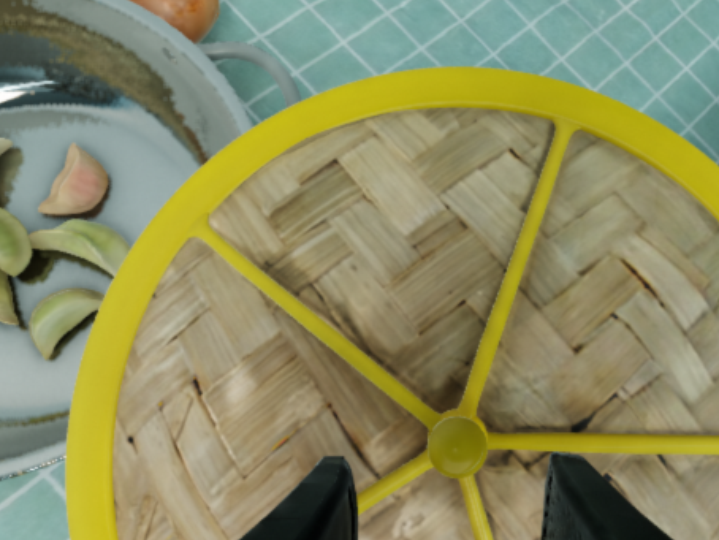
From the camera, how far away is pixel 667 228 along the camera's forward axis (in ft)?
0.46

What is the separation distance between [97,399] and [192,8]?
0.992 ft

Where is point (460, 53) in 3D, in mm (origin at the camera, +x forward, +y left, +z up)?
(442, -85, 174)

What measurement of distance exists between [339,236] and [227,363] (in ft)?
0.15

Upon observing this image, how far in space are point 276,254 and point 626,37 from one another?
454 millimetres

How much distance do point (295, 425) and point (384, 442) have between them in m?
0.02

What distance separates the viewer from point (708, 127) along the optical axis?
0.44 metres

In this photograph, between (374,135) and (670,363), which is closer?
(670,363)

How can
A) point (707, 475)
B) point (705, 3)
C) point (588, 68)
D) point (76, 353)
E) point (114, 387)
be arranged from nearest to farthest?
point (707, 475) < point (114, 387) < point (76, 353) < point (588, 68) < point (705, 3)

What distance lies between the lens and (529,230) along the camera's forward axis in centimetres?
13.8

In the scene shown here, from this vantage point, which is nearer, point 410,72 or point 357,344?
point 357,344

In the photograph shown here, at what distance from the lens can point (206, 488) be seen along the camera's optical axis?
0.14 m

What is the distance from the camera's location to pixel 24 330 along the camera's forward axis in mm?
347

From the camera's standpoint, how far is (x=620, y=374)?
125mm

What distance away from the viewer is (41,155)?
383 mm

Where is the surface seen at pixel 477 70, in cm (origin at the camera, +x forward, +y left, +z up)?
(16.4, -3.7, 6.0)

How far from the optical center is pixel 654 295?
0.13 m

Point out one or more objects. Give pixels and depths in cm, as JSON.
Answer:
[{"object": "pink dumpling", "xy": [64, 198], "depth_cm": 36.0}, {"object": "green dumpling", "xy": [78, 233], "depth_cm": 33.5}]
